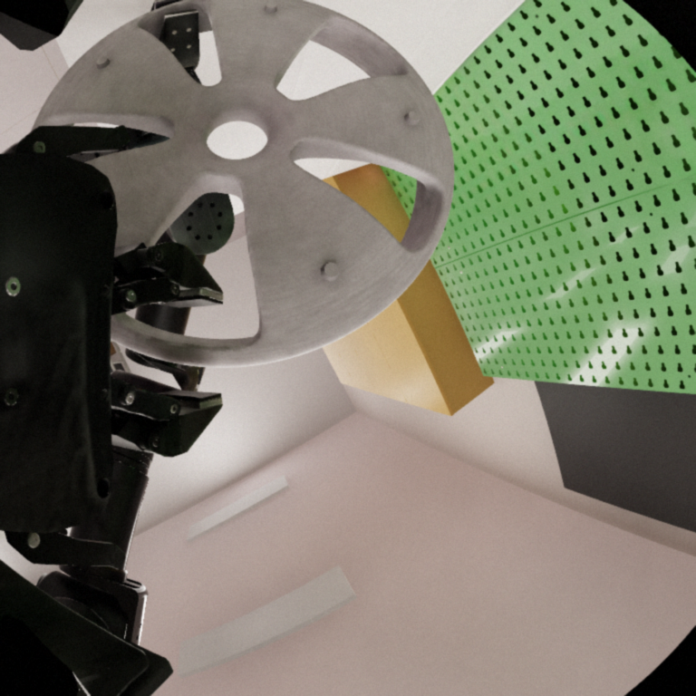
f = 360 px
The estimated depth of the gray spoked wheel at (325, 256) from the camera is 18.4 centimeters.
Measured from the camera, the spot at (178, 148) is 16.9 centimeters away.
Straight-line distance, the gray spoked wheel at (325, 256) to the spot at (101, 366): 13.8 centimeters.
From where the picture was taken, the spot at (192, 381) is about 43.3 centimeters away.
